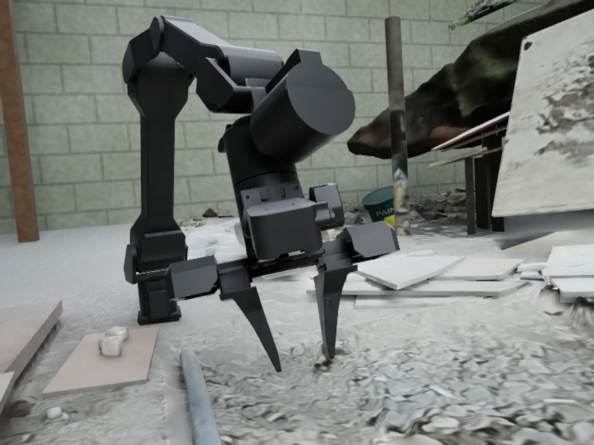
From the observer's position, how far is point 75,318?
75.7cm

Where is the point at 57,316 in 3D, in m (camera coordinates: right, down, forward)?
(-0.367, 0.144, 0.703)

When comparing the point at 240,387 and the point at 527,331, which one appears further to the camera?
the point at 527,331

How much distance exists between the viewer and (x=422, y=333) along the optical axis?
575mm

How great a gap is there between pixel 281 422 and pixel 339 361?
0.492ft

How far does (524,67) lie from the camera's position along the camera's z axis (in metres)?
1.198

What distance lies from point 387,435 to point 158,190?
447 millimetres

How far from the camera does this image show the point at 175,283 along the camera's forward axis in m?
0.344

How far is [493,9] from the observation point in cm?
120.2

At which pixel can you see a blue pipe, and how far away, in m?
(202, 422), 0.362 m

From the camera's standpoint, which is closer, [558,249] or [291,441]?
[291,441]

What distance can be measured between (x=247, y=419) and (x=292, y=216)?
0.207 metres

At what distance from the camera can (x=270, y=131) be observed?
0.333m

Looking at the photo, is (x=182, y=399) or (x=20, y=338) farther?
(x=20, y=338)

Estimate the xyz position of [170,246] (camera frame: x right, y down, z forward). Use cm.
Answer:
(-18.7, 3.5, 67.7)

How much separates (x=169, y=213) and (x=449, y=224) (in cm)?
158.2

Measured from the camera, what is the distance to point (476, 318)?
0.608m

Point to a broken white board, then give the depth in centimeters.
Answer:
(408,271), 81.7 centimeters

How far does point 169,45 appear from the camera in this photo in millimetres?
509
